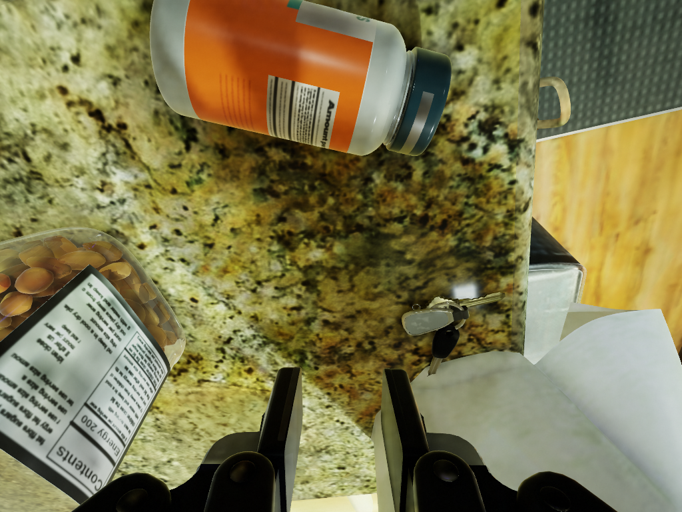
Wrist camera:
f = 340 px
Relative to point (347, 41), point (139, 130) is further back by 6.1cm.
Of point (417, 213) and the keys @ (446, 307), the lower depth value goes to point (417, 213).
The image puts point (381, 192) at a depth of 19.2cm.
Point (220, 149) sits 18.0cm from the camera.
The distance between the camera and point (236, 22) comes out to 11.2cm.
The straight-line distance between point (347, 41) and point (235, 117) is 4.9cm.
